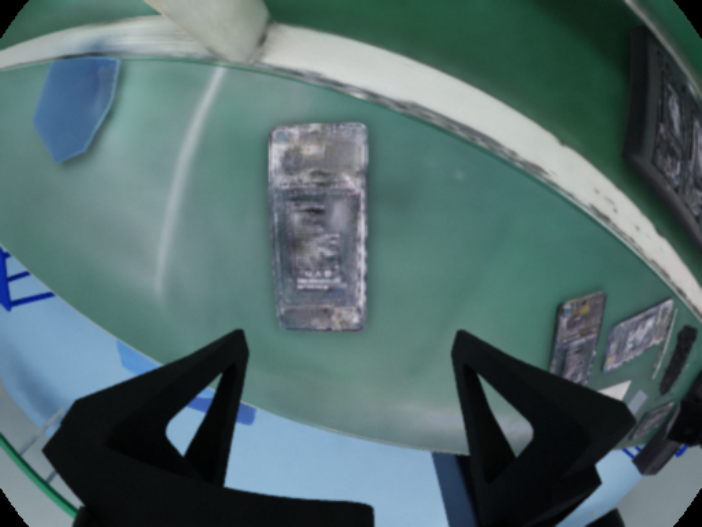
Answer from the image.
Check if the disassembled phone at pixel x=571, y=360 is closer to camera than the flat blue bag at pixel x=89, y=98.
Nope
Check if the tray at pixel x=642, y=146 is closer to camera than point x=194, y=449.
Nope
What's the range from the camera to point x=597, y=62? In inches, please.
6.9
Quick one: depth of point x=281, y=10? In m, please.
0.181
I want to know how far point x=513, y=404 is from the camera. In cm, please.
6.5
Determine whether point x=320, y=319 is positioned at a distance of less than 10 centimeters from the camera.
Nope
